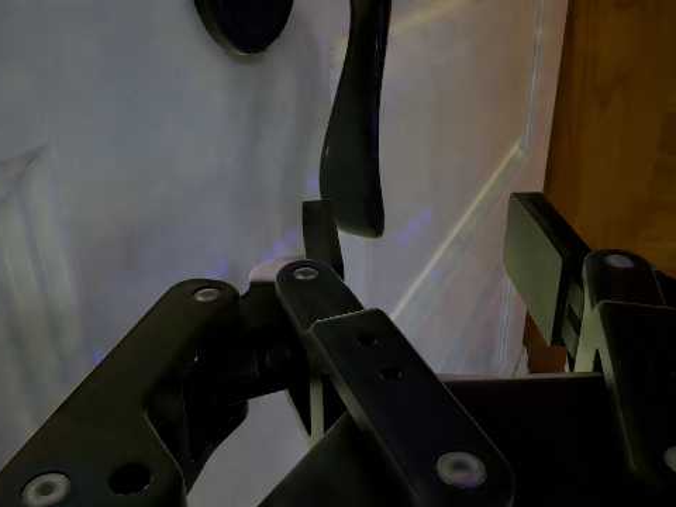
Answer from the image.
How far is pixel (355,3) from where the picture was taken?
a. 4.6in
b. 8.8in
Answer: b
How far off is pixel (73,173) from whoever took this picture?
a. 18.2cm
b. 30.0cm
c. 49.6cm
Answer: a
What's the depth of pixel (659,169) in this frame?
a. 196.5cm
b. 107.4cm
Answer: b
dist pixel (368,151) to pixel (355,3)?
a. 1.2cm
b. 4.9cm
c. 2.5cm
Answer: b
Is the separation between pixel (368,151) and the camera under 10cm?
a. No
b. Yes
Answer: a
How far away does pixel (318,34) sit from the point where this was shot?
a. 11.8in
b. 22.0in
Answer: a
